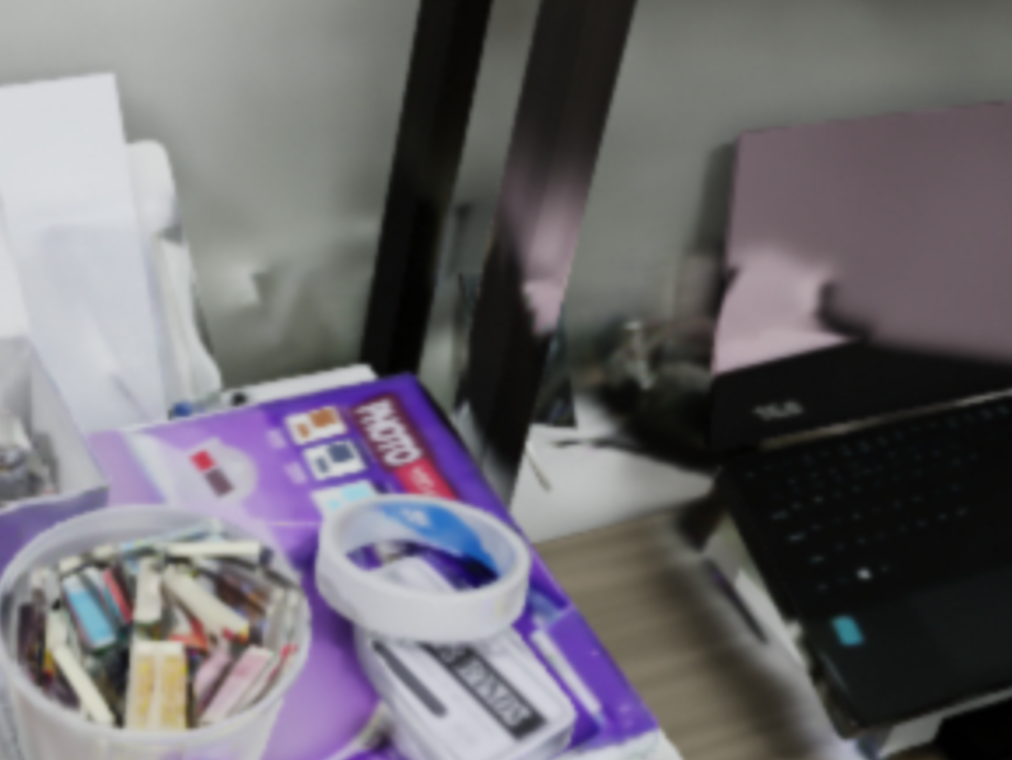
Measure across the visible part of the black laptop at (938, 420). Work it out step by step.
Actual size ≈ 39.4 cm
Edge pixels: (869, 116), (1000, 693)
Size in pixels = sqrt((1000 - 869)^2 + (693 - 116)^2) = 592 px
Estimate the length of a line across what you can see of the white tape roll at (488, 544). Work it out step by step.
Actual size ≈ 8.6 cm
Edge pixels: (318, 551), (528, 586)
Size in pixels = sqrt((528 - 318)^2 + (586 - 551)^2) = 213 px
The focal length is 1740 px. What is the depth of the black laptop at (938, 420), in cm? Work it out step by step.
Distance from the camera = focal length * actual size / size in pixels = 1740 * 39.4 / 592 = 115.8 cm
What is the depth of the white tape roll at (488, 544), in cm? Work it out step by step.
Distance from the camera = focal length * actual size / size in pixels = 1740 * 8.6 / 213 = 70.3 cm
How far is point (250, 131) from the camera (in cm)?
100.2
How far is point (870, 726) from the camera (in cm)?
110.2
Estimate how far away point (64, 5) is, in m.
0.905
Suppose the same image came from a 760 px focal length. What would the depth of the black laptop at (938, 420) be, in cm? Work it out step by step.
Distance from the camera = focal length * actual size / size in pixels = 760 * 39.4 / 592 = 50.6 cm
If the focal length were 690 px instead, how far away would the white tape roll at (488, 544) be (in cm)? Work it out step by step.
Distance from the camera = focal length * actual size / size in pixels = 690 * 8.6 / 213 = 27.9 cm
